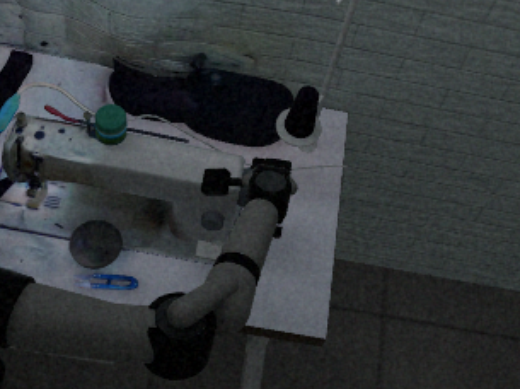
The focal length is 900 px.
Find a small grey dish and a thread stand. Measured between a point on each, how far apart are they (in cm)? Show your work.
Small grey dish: at (89, 239), depth ≈ 171.8 cm
Thread stand: at (314, 139), depth ≈ 171.7 cm
Offset across the image ≈ 47.1 cm
Depth offset = 171.8 - 171.7 = 0.1 cm
Distance = √(offset across the image² + depth offset²) = √(47.1² + 0.1²) = 47.1 cm
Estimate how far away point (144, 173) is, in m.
1.59
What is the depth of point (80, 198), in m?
1.77
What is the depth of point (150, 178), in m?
1.59
